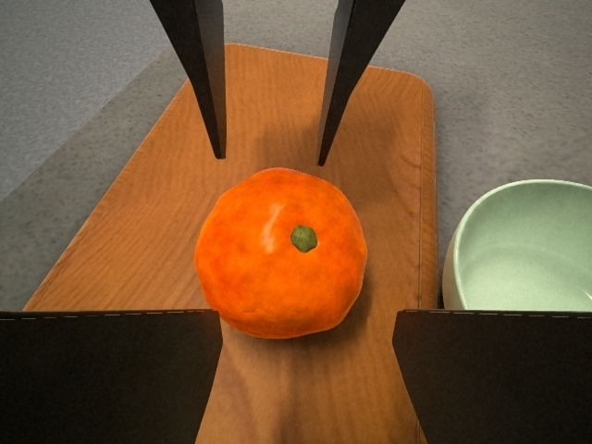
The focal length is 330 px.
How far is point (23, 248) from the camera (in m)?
0.210
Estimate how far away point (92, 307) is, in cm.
17.3
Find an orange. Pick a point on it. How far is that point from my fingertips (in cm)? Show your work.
Where the fingertips would meet: pixel (307, 325), depth ≈ 8.7 cm
Orange: pixel (277, 235), depth ≈ 11.4 cm
Ahead = object depth - fingertip depth = 11.4 - 8.7 = 2.7 cm
Right of the fingertips ≈ -1.0 cm
Down from the fingertips ≈ -2.2 cm
Distance = sqrt(ahead^2 + right^2 + down^2) = sqrt(2.7^2 + (-1.0)^2 + (-2.2)^2) = 3.6 cm
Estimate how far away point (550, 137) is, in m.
0.294
